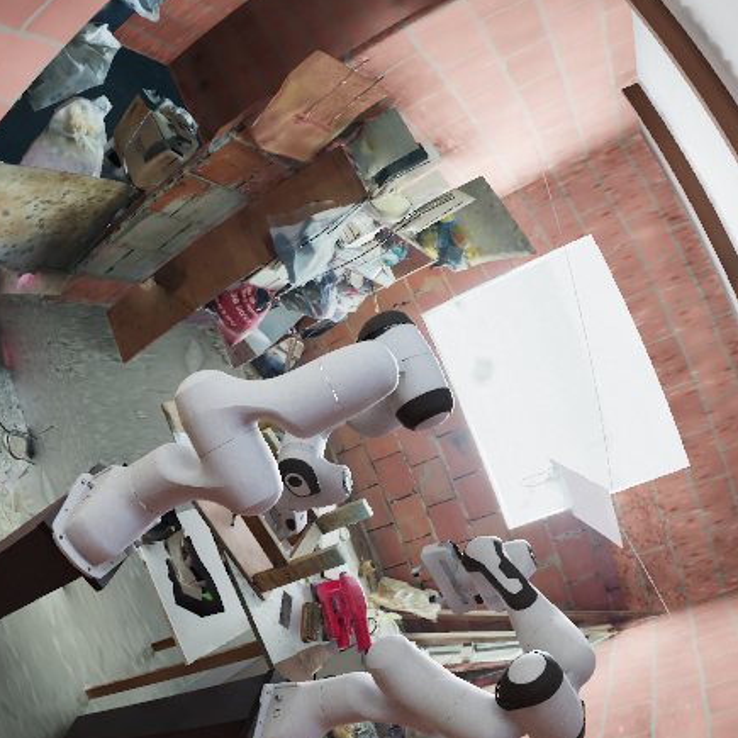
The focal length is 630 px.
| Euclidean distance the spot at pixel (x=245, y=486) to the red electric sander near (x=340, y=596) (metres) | 0.72 |
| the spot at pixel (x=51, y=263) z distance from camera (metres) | 2.25 |
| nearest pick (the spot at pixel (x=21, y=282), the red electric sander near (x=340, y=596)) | red electric sander near (x=340, y=596) |
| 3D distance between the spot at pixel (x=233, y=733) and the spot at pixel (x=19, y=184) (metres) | 1.78 |
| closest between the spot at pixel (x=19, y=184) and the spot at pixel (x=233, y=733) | spot at pixel (x=233, y=733) |
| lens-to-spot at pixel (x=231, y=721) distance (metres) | 1.22 |
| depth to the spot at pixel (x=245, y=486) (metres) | 0.95 |
